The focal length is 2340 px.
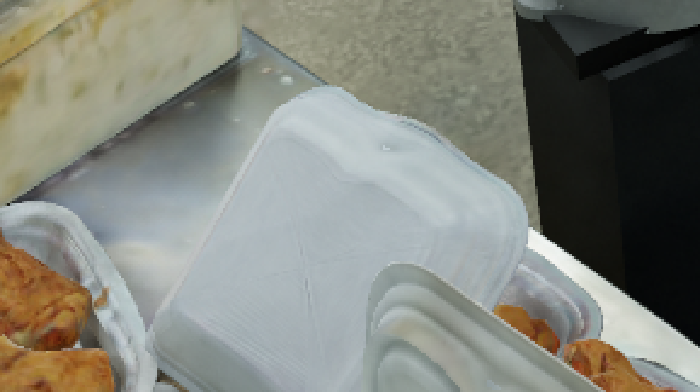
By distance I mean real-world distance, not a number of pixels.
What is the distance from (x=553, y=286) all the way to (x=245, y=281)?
17.5 cm

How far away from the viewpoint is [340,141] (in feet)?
3.966

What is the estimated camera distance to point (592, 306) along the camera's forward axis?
1251 millimetres

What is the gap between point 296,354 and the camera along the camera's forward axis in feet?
3.868

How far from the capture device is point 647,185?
1.517 m

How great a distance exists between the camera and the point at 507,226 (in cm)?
116.2

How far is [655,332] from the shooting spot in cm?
128.7

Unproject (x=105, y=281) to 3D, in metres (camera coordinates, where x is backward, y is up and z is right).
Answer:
(-1.321, -0.048, -0.138)

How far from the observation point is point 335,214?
3.908 ft

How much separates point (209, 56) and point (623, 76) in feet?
0.854

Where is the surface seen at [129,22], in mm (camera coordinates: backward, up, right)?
(-1416, 104, -133)

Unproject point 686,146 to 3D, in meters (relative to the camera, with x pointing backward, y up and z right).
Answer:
(-1.509, 0.032, 0.217)

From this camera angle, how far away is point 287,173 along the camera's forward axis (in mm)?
1213

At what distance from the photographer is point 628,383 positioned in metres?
1.164
